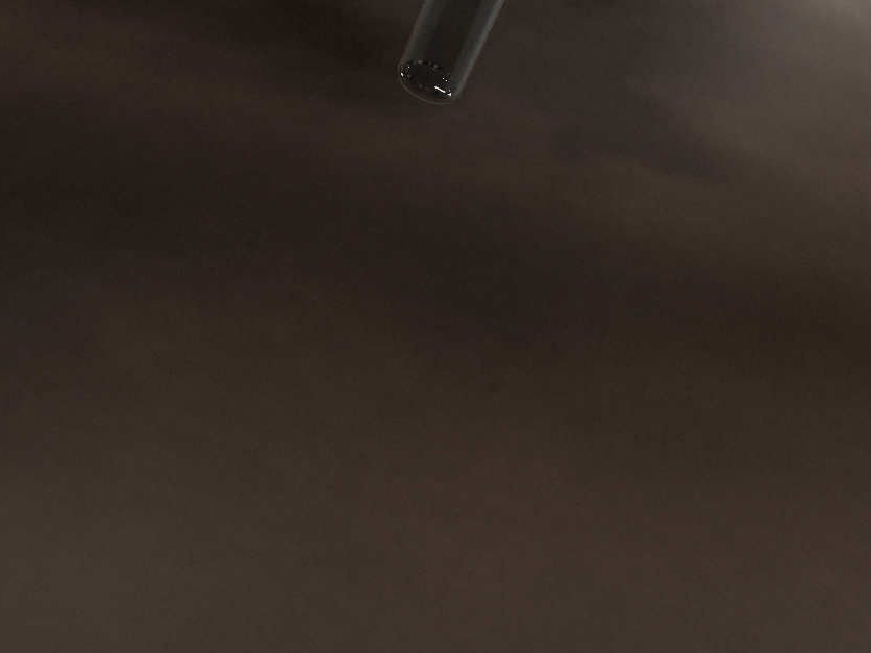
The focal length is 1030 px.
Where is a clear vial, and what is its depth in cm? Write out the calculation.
Pixel: (444, 32)
Edges: (413, 27), (478, 56)
Size in pixels = √((478 - 413)² + (56 - 27)²) = 71 px
Real size ≈ 2.7 cm
Distance = focal length × real size / size in pixels = 1030 × 2.7 / 71 = 39.2 cm
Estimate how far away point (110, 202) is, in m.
0.298
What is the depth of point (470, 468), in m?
0.277
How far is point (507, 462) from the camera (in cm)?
28.3
